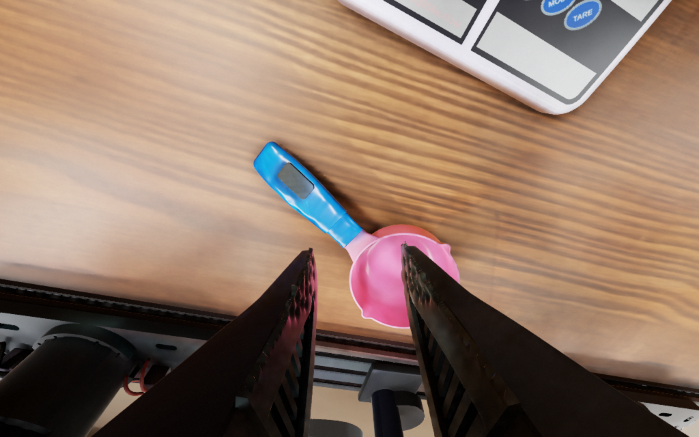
1. which one is more distant the pink scoop at <384, 278> or pixel <439, 418>
The pink scoop at <384, 278> is further away.
2. If you measured from the camera, would pixel <127, 248> or pixel <549, 65> be closer?
That would be pixel <549, 65>.
3. How much distance lies between the pink scoop at <384, 278> and pixel <173, 388>, point to point in meters?
Around 0.182 m, point to point.
